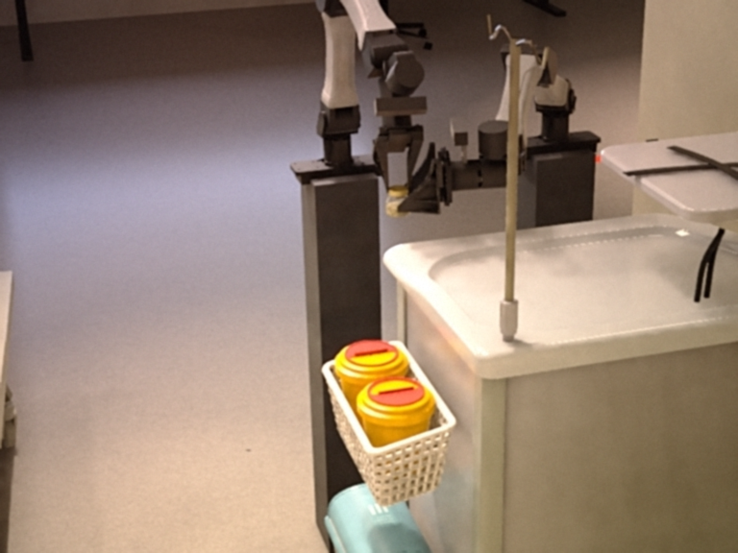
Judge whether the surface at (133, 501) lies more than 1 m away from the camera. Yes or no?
Yes
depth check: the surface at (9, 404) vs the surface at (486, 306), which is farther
The surface at (9, 404) sits farther back.
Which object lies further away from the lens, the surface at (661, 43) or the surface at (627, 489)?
That's the surface at (661, 43).
